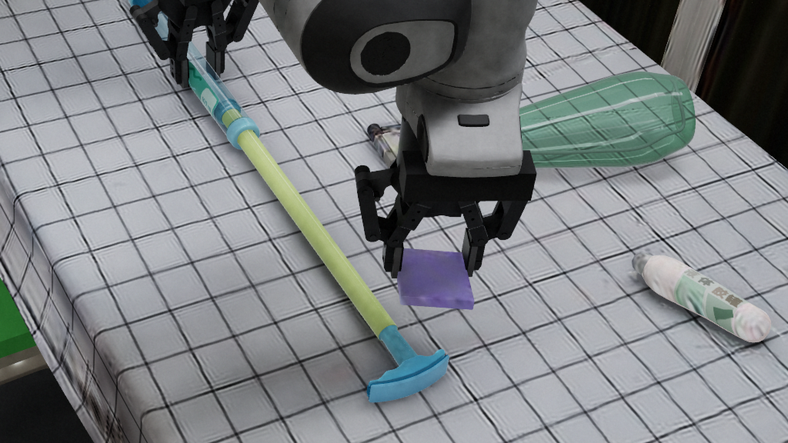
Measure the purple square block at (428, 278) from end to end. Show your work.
True size ≈ 5.8 cm
Endpoints: (397, 276), (469, 281)
Size in the image = √((469 - 397)² + (281 - 276)²) = 72 px
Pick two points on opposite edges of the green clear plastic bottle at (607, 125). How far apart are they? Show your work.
True size ≈ 8.9 cm
Endpoints: (601, 79), (614, 167)
Size in the image = √((614 - 601)² + (167 - 79)²) = 89 px
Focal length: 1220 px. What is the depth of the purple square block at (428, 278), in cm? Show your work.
Distance from the camera = focal length · true size / size in the image = 1220 · 5.8 / 72 = 98.3 cm
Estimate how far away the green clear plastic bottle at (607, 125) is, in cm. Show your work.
Distance from the camera = focal length · true size / size in the image = 1220 · 8.9 / 89 = 122.0 cm
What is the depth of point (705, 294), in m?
1.08
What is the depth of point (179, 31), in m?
1.22
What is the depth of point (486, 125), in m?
0.82
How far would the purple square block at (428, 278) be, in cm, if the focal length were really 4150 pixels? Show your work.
Distance from the camera = focal length · true size / size in the image = 4150 · 5.8 / 72 = 334.3 cm
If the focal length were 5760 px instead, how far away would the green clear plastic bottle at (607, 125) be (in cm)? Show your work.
Distance from the camera = focal length · true size / size in the image = 5760 · 8.9 / 89 = 576.0 cm
